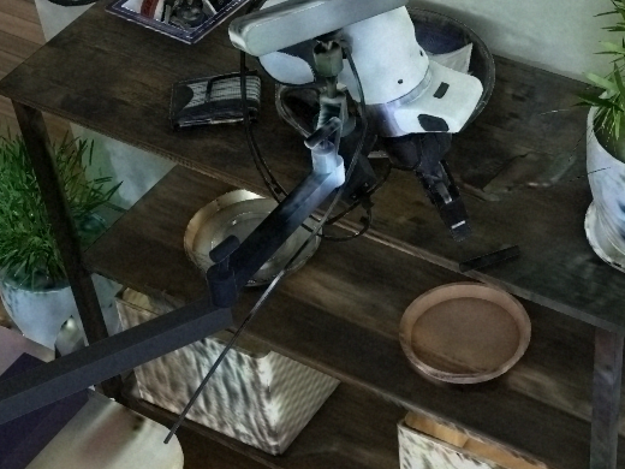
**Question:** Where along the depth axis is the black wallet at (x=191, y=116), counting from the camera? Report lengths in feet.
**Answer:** about 6.1 ft

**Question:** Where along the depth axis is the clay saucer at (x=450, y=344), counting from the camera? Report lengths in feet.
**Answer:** about 6.5 ft

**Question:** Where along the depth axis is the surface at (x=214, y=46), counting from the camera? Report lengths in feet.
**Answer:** about 6.5 ft

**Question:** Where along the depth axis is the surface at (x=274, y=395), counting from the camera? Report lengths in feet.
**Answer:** about 7.2 ft

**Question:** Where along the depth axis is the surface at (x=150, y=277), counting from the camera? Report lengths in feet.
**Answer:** about 7.1 ft

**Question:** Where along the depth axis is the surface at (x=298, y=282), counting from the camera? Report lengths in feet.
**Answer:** about 7.0 ft

